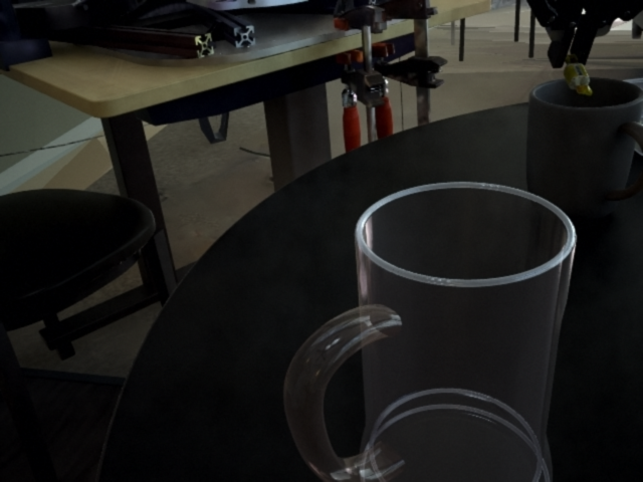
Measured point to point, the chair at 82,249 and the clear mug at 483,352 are 108.7 centimeters apart.
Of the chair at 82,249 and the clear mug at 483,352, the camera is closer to the clear mug.
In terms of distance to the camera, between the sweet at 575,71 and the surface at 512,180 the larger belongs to the surface at 512,180.
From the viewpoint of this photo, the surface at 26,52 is 89.3 centimeters away.
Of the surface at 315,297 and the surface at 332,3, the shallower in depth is the surface at 315,297.
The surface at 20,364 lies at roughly 168.1 centimeters from the camera.
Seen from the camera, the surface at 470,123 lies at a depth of 79.9 centimeters.
